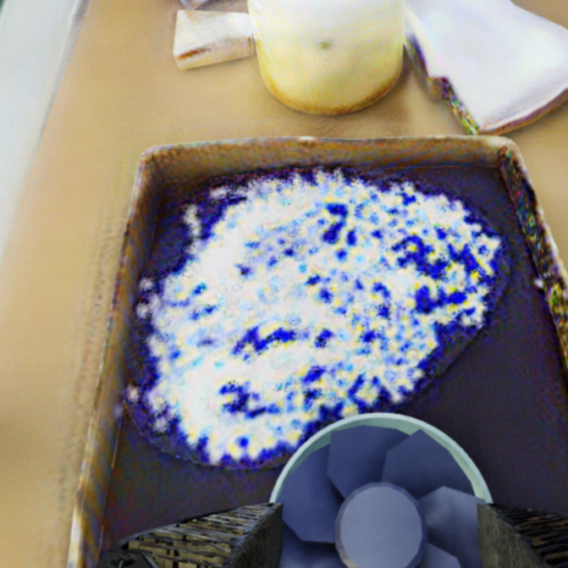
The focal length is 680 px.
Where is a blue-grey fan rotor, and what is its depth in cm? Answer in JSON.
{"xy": [354, 488], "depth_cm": 18.1}
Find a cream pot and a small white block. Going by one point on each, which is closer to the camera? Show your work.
Cream pot: pixel (343, 41), depth ~ 28.7 cm
Small white block: pixel (203, 36), depth ~ 33.9 cm
Comparison: 28.7 < 33.9
Closer to the camera: cream pot
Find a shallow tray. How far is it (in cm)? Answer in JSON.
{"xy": [556, 450], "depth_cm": 22.1}
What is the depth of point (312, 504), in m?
0.18
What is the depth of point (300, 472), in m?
0.18
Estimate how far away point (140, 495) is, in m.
0.21
